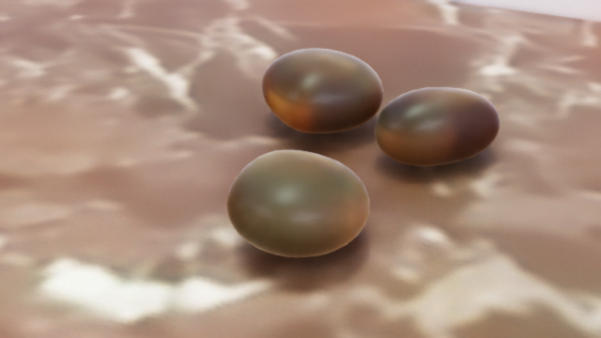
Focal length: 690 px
A string stretched from the spot at pixel (274, 227) to the spot at pixel (473, 149) would measure 3 in.
A string stretched from the spot at pixel (403, 117) to the spot at pixel (241, 184) would measure 2 in.
A string stretched from the spot at pixel (481, 144) to the spot at pixel (266, 230) would measure 3 in.
The distance from the camera to the spot at pixel (274, 227) is 6 in.
The distance between the lens and the spot at pixel (481, 144) is 8 in.
From the viewpoint of this photo, the spot at pixel (306, 227) is 6 in away.
